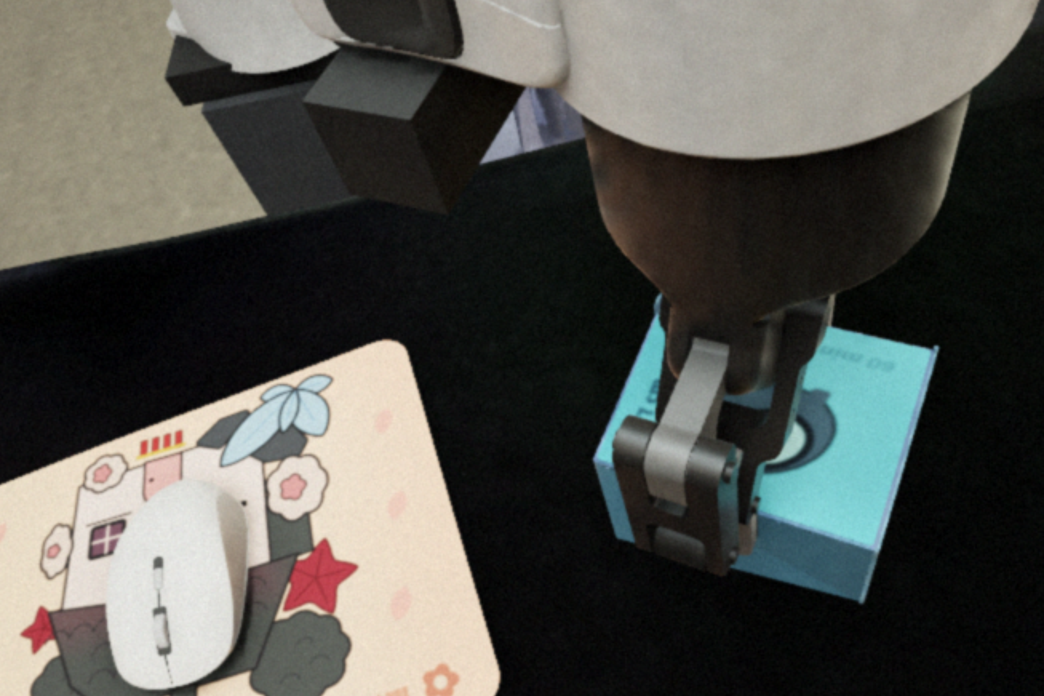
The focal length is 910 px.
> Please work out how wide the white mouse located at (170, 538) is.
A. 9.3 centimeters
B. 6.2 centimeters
B
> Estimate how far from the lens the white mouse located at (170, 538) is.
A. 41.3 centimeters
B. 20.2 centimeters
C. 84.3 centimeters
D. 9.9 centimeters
A
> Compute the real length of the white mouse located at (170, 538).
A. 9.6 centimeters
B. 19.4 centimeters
A
